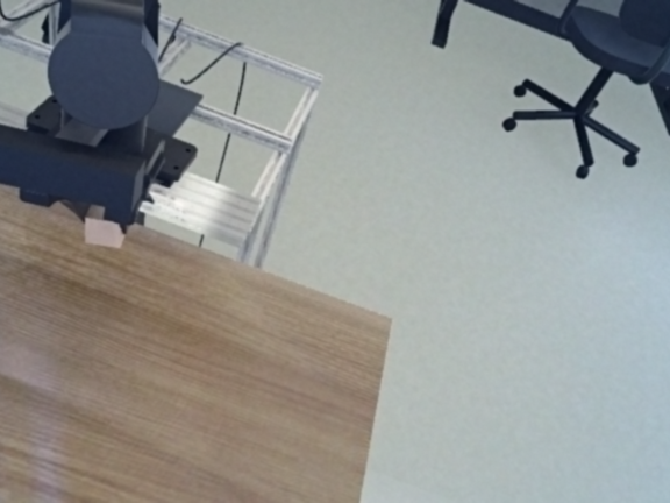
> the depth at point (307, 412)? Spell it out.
Sixty centimetres
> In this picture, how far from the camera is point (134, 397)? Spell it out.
Fifty-five centimetres
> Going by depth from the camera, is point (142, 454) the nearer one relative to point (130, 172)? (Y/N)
N
